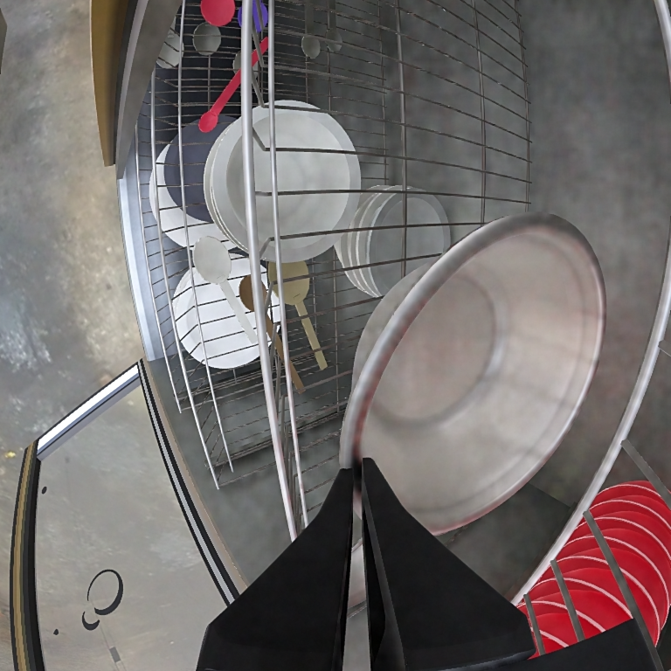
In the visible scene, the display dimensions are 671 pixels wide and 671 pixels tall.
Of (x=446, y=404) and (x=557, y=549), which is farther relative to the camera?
(x=446, y=404)

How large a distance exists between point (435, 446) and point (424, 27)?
58.3 centimetres

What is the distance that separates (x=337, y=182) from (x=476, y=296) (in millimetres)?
280

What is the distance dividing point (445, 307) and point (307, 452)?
0.465 m

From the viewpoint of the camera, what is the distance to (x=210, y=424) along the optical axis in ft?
2.077

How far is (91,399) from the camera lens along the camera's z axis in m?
0.845

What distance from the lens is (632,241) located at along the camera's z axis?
0.271 m

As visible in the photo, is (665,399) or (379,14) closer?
(665,399)

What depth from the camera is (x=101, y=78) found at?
0.211m

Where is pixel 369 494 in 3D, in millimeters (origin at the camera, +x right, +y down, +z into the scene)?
(8, 39, 79)

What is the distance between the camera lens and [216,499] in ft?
1.507

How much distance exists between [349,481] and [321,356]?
0.473 meters

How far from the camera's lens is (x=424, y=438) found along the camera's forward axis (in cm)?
18.1

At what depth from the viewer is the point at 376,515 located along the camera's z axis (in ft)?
0.226

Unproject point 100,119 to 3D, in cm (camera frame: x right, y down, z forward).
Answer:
(-31.4, -28.9, 32.7)

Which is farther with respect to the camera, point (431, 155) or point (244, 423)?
point (244, 423)

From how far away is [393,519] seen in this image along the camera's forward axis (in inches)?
2.62
